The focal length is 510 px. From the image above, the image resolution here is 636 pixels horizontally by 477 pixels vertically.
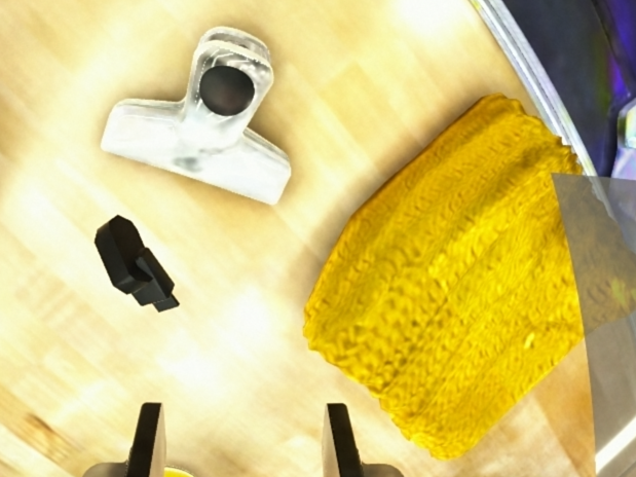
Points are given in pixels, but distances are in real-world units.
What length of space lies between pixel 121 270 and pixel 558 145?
226mm

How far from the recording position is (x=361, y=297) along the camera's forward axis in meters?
0.237

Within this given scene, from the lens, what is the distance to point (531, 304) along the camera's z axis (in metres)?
0.253

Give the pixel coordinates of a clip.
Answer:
(194, 147)

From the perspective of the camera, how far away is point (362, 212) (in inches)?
9.77

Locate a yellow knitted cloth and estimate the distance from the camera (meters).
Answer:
(468, 223), 0.234 meters

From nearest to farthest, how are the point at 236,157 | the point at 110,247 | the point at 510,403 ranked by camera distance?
the point at 110,247 < the point at 236,157 < the point at 510,403

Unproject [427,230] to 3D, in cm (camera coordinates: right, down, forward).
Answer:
(5.1, -0.4, 23.7)

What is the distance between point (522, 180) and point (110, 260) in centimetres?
20.4

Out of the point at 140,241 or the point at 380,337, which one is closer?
the point at 140,241

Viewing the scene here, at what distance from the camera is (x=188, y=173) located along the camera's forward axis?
0.750 feet

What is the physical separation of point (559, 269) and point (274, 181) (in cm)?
15.2

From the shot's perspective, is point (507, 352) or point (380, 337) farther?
point (507, 352)

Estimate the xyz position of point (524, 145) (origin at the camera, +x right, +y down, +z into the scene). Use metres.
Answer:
(0.101, -0.046, 0.235)

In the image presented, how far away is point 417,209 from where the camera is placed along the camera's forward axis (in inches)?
9.41

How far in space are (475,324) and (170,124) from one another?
0.173m

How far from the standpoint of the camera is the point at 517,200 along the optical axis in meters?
0.234

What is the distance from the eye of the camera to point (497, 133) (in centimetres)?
23.8

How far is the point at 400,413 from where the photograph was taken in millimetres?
249
